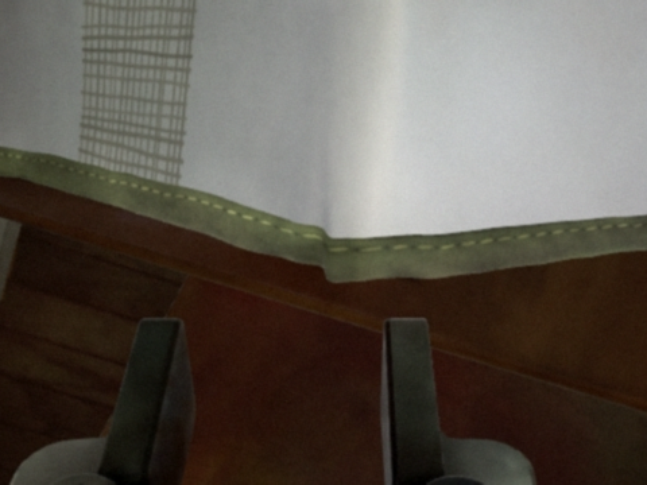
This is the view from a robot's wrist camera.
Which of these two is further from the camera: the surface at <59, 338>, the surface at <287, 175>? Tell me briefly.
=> the surface at <59, 338>
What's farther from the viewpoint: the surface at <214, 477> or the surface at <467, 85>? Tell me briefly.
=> The surface at <214, 477> is further.
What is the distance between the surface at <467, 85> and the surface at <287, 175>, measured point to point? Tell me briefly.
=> About 5.1 cm.
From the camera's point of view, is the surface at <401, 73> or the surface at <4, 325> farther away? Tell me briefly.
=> The surface at <4, 325> is deeper.
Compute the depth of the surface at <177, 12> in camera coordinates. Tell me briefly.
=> 28.8 cm from the camera.
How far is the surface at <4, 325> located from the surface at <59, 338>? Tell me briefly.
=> That's roughly 6.7 cm.
